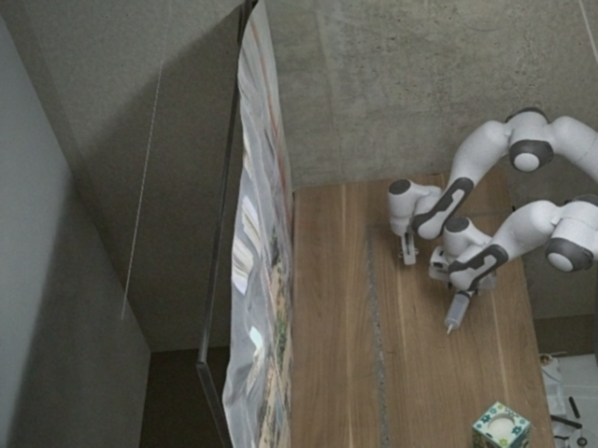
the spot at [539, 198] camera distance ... 3.97 m
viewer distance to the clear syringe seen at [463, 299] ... 3.40 m
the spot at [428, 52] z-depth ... 3.52 m
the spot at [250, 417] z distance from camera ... 2.57 m
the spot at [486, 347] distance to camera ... 3.32 m
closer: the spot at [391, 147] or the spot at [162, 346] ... The spot at [391, 147]
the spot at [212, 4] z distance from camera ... 3.39 m
